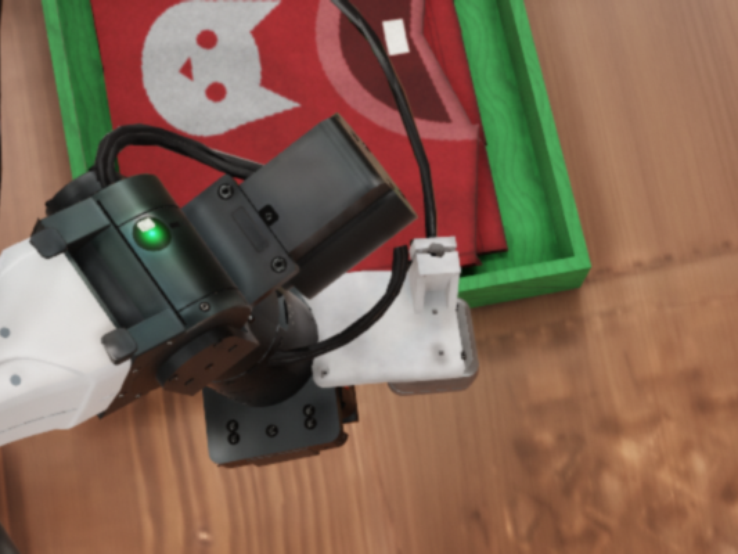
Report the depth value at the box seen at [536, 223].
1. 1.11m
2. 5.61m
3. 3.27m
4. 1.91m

1.

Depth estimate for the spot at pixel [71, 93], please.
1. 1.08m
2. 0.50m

1.

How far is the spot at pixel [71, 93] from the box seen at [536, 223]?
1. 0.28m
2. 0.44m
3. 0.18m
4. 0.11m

1.

